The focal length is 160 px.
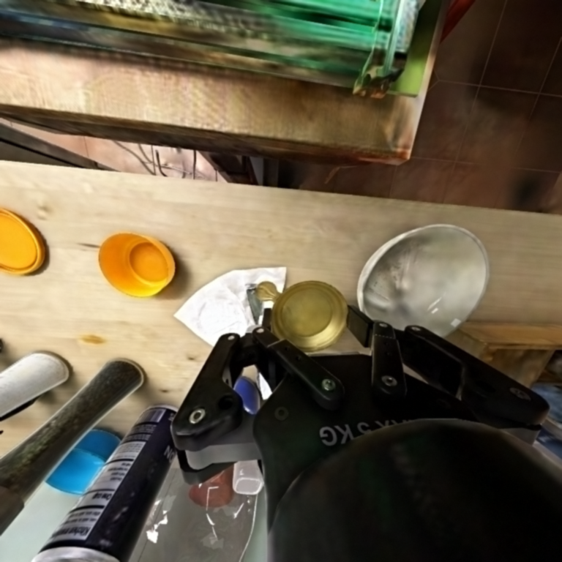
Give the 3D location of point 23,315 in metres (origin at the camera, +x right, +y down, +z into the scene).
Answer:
(-0.363, 0.049, 0.230)

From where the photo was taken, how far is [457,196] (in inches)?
41.32

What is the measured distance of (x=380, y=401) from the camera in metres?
0.07

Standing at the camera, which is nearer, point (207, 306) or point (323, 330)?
point (323, 330)

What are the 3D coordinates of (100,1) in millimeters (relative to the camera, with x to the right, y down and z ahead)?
(-167, -258, 151)

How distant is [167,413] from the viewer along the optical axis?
0.891 feet

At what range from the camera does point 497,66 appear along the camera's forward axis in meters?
0.88

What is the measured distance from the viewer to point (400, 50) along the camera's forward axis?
0.17 m

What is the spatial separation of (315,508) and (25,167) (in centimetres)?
36.8

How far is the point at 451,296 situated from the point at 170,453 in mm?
452

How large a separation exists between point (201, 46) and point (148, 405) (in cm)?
50.3

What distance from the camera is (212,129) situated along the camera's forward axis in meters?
0.21

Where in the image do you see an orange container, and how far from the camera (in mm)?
(148,258), 213 mm

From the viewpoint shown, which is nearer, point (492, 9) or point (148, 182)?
point (148, 182)

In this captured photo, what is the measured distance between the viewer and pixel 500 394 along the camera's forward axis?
0.07m

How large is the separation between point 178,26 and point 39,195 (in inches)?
9.28

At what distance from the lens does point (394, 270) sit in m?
0.22

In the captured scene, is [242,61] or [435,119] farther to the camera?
[435,119]
